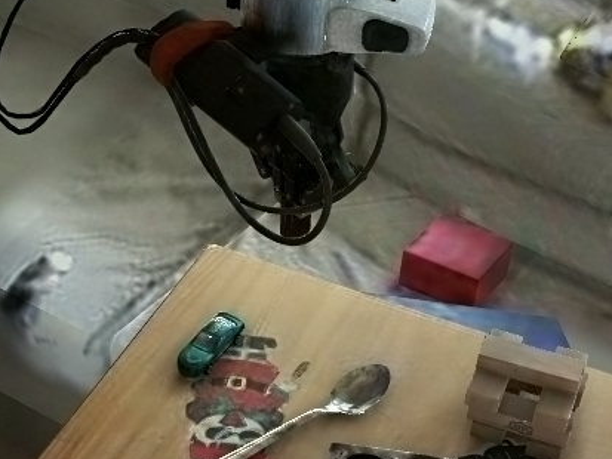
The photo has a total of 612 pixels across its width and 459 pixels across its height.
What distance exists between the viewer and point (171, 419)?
1086mm

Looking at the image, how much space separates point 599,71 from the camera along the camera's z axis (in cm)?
213.6

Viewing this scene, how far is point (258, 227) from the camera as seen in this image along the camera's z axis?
3.072 ft

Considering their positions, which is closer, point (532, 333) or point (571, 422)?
point (571, 422)

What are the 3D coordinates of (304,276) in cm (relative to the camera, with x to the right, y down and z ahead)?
(-0.1, 3.9, 122.8)

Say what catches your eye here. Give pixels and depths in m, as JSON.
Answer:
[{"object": "metal spoon", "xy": [356, 390], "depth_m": 1.117}, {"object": "green toy car", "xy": [206, 341], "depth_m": 1.131}, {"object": "red box", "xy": [452, 250], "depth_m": 2.123}]

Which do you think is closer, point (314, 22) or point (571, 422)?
point (314, 22)

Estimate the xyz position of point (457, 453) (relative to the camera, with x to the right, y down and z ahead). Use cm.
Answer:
(11.2, 16.6, 107.8)

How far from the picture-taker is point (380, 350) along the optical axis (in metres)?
1.162

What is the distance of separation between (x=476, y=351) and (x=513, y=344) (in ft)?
0.271

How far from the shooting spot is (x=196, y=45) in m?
0.968

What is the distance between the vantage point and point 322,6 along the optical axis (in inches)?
37.35

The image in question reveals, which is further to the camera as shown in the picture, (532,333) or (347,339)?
(532,333)

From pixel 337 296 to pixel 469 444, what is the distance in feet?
0.616

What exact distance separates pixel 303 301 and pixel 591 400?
0.245m

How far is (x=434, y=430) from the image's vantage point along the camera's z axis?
3.596 feet

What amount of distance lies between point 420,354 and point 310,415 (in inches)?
4.84

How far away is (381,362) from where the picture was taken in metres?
1.151
